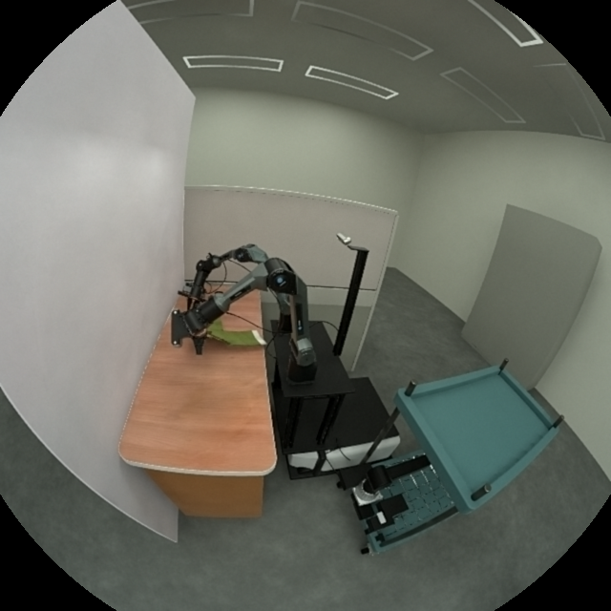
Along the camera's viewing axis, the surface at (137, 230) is 64.4cm out.
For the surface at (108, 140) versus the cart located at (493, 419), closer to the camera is the surface at (108, 140).
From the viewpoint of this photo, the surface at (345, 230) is 141.5cm away.
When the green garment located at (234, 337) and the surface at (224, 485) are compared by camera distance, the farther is the green garment located at (234, 337).
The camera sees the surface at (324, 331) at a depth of 116.4cm.
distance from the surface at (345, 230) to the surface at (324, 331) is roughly 64.0cm
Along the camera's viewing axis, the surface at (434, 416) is 68.9cm out.
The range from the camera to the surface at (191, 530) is 73.3cm.
